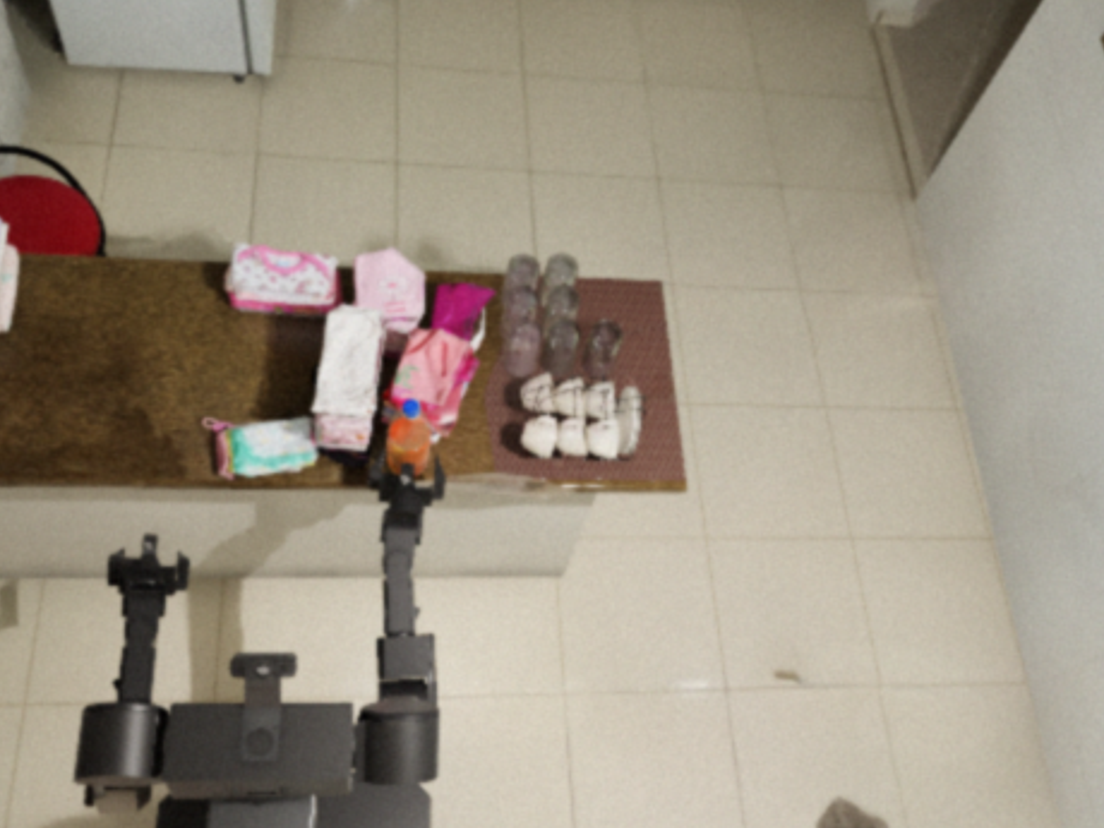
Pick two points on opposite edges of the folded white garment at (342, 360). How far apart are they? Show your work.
Physical span ≈ 10.9 cm
Edge pixels: (321, 357), (378, 365)
Span in pixels = sqrt((378 - 321)^2 + (365 - 357)^2) = 58 px
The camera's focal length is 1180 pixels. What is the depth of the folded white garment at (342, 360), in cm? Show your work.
Depth = focal length * physical span / span in pixels = 1180 * 10.9 / 58 = 221.8 cm
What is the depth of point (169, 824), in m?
2.610
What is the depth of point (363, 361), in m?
2.259
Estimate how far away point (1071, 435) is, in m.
3.229
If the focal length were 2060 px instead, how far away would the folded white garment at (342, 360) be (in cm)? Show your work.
Depth = focal length * physical span / span in pixels = 2060 * 10.9 / 58 = 387.1 cm
